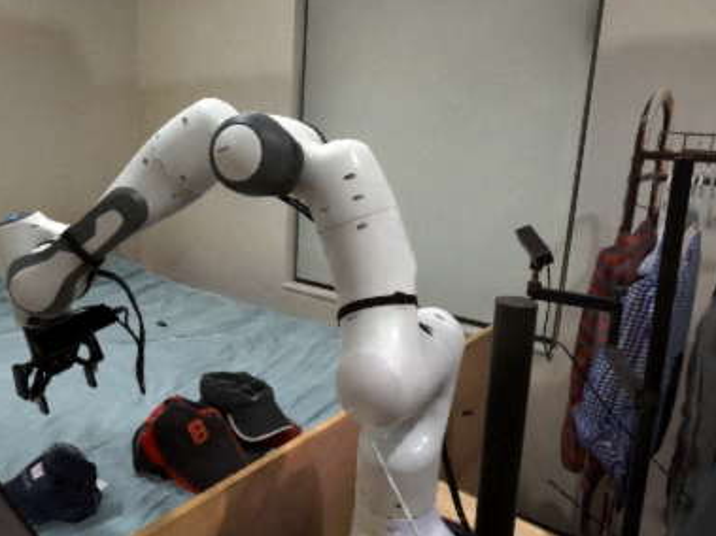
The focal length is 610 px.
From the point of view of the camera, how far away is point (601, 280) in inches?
56.72

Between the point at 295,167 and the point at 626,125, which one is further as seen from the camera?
the point at 626,125

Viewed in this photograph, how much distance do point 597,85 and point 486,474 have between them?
188.3 cm

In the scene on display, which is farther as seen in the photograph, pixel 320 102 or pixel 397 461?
pixel 320 102

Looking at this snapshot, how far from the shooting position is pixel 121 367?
171.5 cm

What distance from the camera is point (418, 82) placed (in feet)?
7.892

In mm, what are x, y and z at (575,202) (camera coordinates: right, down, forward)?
(726, -220, 2081)

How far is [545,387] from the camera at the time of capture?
225.3 centimetres

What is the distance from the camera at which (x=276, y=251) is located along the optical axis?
2.868m

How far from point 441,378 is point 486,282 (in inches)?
65.55

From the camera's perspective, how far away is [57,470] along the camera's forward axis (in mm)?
1104

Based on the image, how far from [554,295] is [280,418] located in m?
0.628

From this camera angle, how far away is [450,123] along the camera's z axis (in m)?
2.360

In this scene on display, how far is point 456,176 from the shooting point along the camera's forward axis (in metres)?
2.383

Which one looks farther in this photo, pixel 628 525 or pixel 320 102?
pixel 320 102

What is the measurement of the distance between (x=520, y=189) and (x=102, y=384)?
5.077 feet

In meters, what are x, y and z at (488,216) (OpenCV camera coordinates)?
(0.492, -0.198, 2.338)

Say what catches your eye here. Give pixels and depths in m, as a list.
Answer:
- blue cap (59, 478): 1.108 m
- black cap (246, 401): 1.335 m
